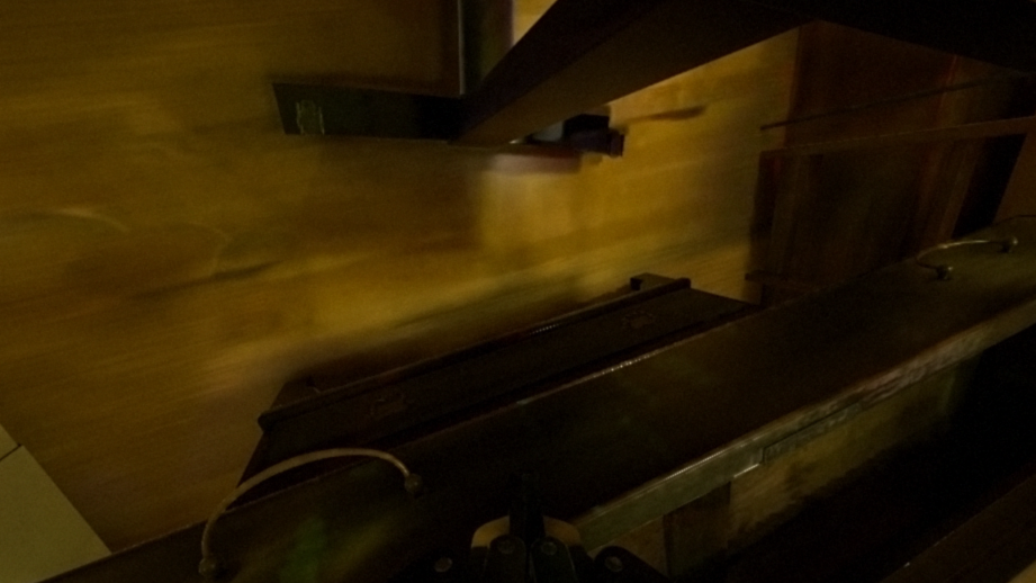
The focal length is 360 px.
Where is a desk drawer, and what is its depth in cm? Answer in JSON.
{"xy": [647, 328], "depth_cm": 74.8}
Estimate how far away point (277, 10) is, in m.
0.617
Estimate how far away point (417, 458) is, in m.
0.209
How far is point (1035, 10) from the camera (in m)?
0.185
